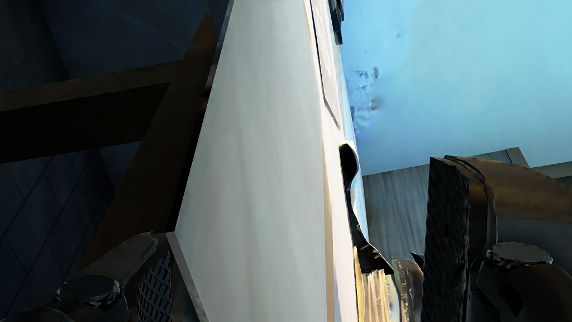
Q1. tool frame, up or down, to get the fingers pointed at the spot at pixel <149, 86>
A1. Down.

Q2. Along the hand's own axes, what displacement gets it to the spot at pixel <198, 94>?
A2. Left: 7.1 centimetres / down: 2.9 centimetres / forward: 38.3 centimetres.

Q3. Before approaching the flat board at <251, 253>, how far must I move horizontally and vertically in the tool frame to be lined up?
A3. Left: 1.5 centimetres / down: 4.5 centimetres.

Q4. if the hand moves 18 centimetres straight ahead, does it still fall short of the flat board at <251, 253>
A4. No.

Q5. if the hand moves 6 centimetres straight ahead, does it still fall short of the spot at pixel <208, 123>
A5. Yes.

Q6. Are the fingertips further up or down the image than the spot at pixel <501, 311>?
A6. Up.

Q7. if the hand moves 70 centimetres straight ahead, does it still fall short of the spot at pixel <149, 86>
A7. No.

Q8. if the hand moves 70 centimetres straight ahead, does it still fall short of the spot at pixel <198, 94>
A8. No.

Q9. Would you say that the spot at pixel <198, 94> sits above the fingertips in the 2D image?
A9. Yes.

